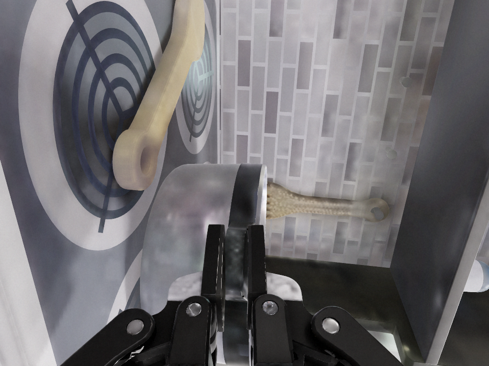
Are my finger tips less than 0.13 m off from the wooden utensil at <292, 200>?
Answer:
no
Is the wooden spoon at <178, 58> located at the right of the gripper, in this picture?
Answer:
no
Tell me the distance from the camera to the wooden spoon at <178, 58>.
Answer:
0.190 m
